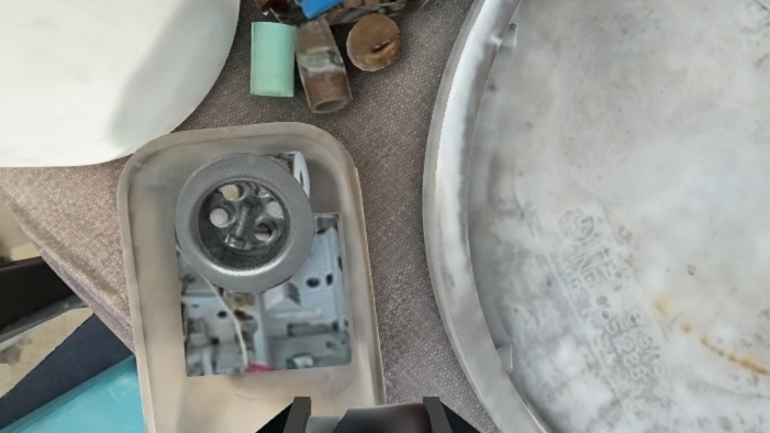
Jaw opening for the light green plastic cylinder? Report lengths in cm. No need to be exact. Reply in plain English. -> Around 2 cm across.
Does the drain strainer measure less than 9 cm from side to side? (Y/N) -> Y
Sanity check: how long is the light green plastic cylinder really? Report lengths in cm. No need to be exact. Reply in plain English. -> I'd guess 3 cm.
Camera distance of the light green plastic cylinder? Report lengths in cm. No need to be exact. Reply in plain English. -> 18 cm, roughly.
